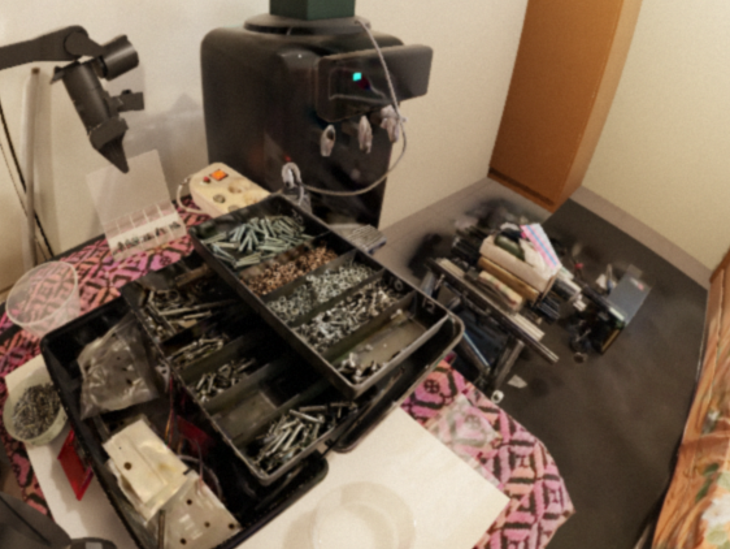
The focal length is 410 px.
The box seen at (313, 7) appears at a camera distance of 60.7 centimeters.
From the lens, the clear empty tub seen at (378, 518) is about 35.4 centimeters away.
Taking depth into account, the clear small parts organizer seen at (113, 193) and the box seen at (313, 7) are 47.5 centimeters apart.
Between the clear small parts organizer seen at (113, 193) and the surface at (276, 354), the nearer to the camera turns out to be the surface at (276, 354).
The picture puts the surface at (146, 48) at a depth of 76.4 centimeters.
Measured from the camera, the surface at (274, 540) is 32.9 centimeters away.
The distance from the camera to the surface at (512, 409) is 130.0 centimeters.
